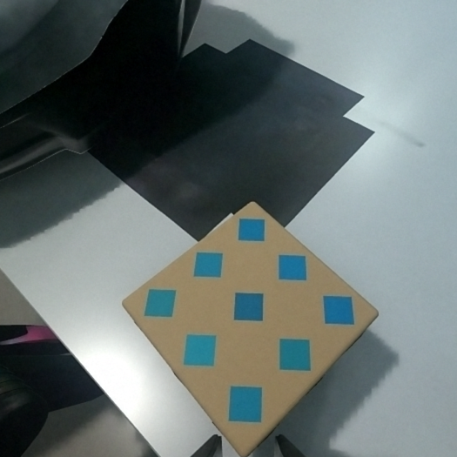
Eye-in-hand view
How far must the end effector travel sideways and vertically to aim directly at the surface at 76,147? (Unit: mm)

102mm left; 75mm up.

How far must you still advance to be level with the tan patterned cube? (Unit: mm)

Roughly 13mm.

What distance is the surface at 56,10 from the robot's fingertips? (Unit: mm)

Roughly 186mm.

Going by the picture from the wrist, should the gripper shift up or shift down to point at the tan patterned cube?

Up.

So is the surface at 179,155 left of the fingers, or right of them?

Left.

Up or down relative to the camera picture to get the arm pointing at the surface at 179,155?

Up.

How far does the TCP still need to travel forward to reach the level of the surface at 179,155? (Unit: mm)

Roughly 141mm.

